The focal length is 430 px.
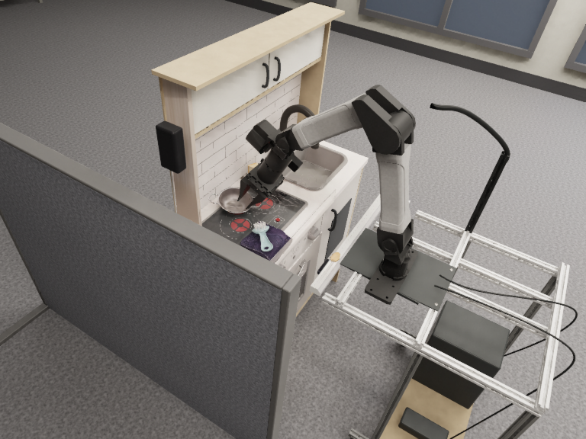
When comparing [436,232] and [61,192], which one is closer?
[61,192]

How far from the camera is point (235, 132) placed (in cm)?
119.9

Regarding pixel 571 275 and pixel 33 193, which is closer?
pixel 33 193

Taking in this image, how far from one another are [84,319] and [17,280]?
47.0 cm

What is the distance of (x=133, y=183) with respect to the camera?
227.4 cm

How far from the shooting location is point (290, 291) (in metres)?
0.774

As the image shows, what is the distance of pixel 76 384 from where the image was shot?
1459 mm

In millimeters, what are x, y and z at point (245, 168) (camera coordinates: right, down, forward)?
(-146, -156, 1332)

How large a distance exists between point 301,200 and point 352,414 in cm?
76.1

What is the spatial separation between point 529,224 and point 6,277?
2476mm

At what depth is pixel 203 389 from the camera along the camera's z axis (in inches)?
50.24

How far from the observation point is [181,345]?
1.178 meters

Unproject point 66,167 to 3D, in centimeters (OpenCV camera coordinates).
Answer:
(-51.5, -11.9, 98.4)

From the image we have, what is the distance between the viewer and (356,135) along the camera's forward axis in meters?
2.828

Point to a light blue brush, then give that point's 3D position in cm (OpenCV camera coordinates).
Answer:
(263,238), at (-7.4, 4.9, 109.8)

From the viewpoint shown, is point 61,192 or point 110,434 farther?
point 110,434

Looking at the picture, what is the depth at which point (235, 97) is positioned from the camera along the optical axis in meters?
1.018

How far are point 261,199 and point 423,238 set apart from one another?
125.5cm
